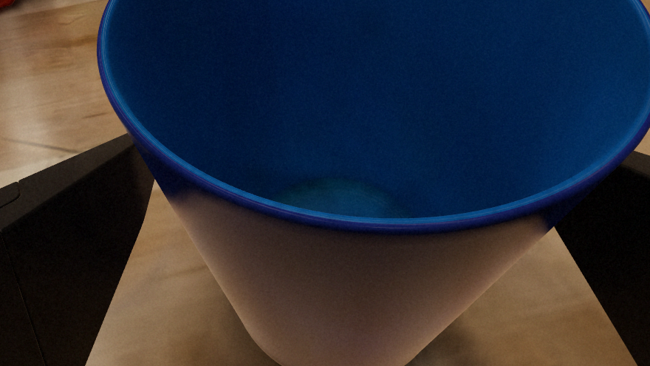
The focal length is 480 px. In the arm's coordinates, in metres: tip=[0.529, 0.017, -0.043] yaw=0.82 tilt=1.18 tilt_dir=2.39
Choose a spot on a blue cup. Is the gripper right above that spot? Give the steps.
Blue cup: at (244, 58)
Going straight down, the gripper lands at: (330, 245)
Offset right in the picture ≈ -0.023 m
Offset up in the picture ≈ 0.021 m
Picture right, in the arm's axes = (cos(yaw), sin(yaw)) = (cos(0.82), sin(0.82)) = (0.682, 0.731)
Picture up, in the arm's axes = (-sin(yaw), cos(yaw)) = (-0.731, 0.682)
Move = offset right × picture right + offset up × picture up = -0.023 × (0.682, 0.731) + 0.021 × (-0.731, 0.682) = (-0.031, -0.002) m
New position = tip + move = (0.529, 0.017) + (-0.031, -0.002) = (0.498, 0.015) m
Length of the move = √((-0.031)² + (-0.002)²) = 0.031 m
Lined up (within 0.02 m)? 0.031 ≥ 0.02, so no
